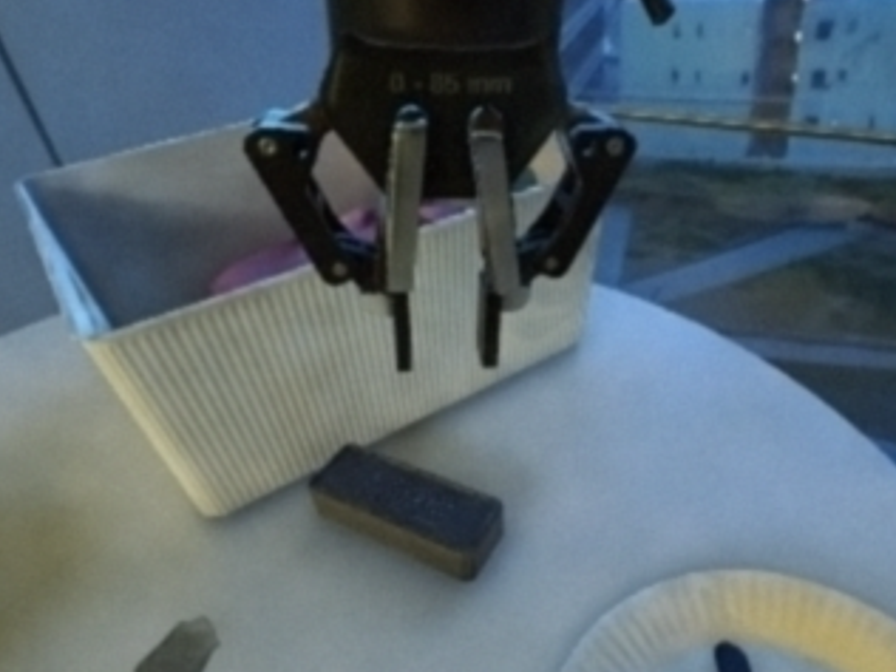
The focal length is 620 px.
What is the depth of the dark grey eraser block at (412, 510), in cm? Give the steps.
Actual size ≈ 13.0 cm
Endpoints: (320, 469), (495, 547)
Apparent size = sqrt((495 - 320)^2 + (547 - 469)^2) = 192 px
Distance = focal length * actual size / apparent size = 620 * 13.0 / 192 = 42.0 cm
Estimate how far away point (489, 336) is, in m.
0.262
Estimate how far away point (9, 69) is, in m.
0.774
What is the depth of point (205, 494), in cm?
41.0
